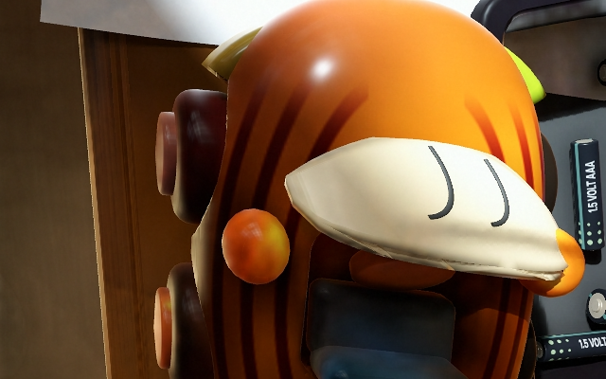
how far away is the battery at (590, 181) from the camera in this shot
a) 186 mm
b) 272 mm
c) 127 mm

b)

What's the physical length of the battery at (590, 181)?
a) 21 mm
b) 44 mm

b)

